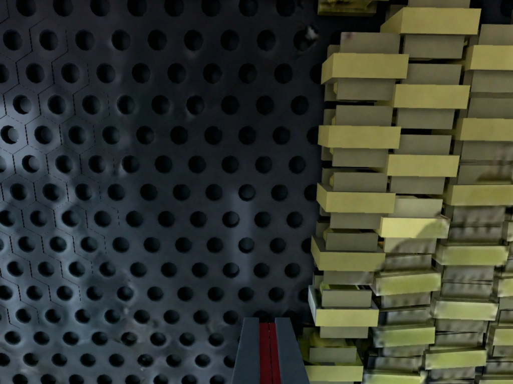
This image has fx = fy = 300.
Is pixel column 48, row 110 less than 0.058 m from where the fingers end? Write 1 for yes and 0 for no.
0
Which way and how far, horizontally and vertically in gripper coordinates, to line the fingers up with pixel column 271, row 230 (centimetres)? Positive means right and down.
(0.1, -3.9)
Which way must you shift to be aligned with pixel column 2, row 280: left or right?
left
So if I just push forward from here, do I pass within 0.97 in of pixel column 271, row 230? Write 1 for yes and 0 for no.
0
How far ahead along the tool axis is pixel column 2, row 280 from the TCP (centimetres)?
0.7
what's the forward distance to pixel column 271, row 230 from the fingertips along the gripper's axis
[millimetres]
7
